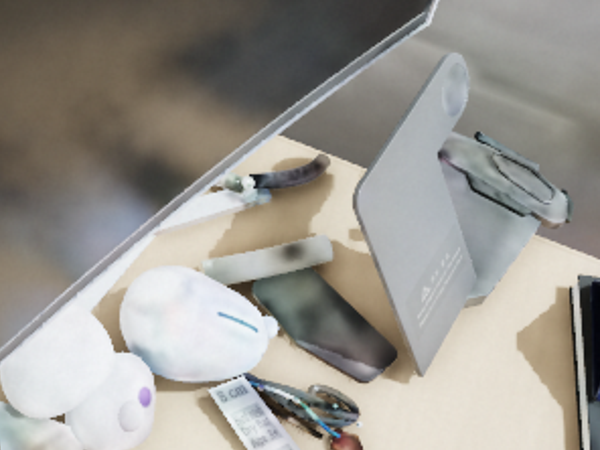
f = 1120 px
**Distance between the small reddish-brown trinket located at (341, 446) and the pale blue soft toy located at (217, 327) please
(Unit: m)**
about 0.086 m

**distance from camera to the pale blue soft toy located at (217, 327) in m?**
about 0.551 m

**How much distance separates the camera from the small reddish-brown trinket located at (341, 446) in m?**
about 0.566 m

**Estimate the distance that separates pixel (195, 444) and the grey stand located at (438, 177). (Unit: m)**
about 0.180 m

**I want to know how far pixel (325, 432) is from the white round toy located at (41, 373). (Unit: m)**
about 0.151 m

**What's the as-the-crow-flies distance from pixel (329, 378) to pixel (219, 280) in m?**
about 0.077 m

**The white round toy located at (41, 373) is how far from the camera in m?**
about 0.510 m

